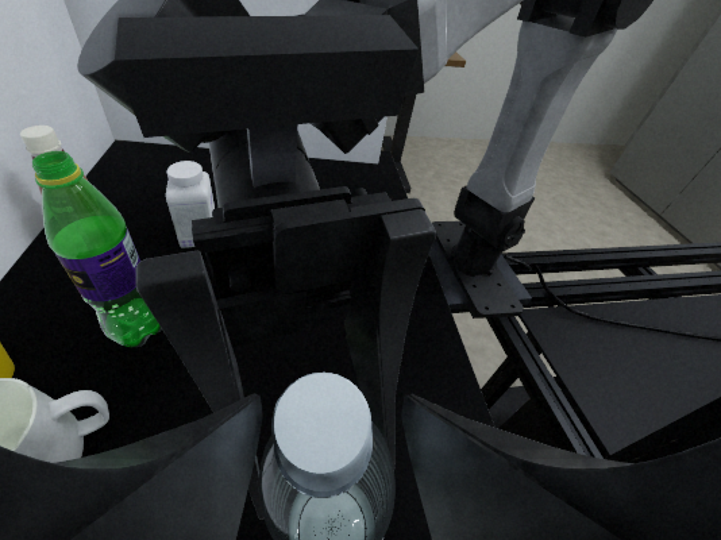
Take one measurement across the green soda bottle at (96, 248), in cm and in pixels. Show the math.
Actual span ≈ 21.2 cm
Edge pixels: (38, 155), (150, 334)
Apparent span = √((150 - 38)² + (334 - 155)²) = 211 px
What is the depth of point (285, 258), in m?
0.140
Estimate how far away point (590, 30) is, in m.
0.286
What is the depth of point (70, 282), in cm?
48.1
